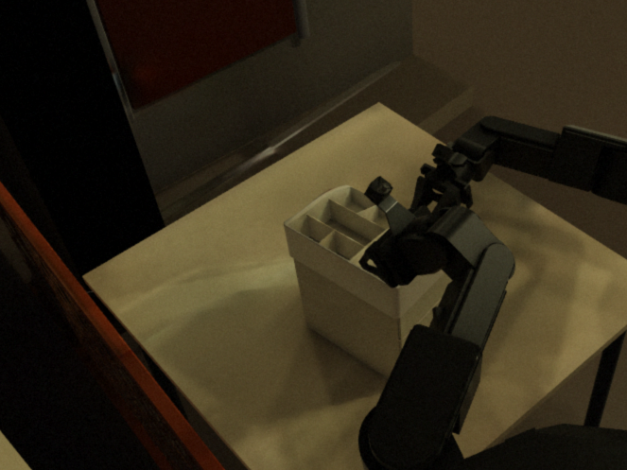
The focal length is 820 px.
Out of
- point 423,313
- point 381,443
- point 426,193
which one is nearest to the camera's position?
point 381,443

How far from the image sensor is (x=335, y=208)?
1.384 m

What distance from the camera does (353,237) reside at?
1.376 metres

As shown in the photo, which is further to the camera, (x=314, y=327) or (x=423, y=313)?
(x=314, y=327)

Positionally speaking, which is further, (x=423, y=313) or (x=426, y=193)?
(x=426, y=193)

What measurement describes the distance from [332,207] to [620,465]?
69.4 cm

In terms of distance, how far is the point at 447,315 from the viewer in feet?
3.143

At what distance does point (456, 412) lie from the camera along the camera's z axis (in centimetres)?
87.0

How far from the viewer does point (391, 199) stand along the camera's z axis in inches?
43.04

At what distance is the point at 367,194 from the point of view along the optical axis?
1.086m

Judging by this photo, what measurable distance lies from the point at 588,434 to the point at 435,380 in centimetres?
17.3

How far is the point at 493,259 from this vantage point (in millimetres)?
991

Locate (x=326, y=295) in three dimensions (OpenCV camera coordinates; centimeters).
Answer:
(2.3, 10.2, 138.6)

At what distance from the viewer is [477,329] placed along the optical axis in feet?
3.109

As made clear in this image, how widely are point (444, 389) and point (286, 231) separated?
1.701 feet

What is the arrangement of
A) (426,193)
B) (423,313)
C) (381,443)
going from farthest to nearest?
(426,193), (423,313), (381,443)

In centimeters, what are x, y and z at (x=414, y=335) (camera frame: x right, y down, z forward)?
(11.5, 11.4, 92.1)

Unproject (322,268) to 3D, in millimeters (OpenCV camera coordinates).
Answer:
(14, 54, 1323)

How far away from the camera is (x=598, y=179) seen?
4.737 ft

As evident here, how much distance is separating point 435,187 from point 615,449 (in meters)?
0.719

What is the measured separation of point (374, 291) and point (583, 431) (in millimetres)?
456

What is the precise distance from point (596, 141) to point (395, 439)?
0.796 metres
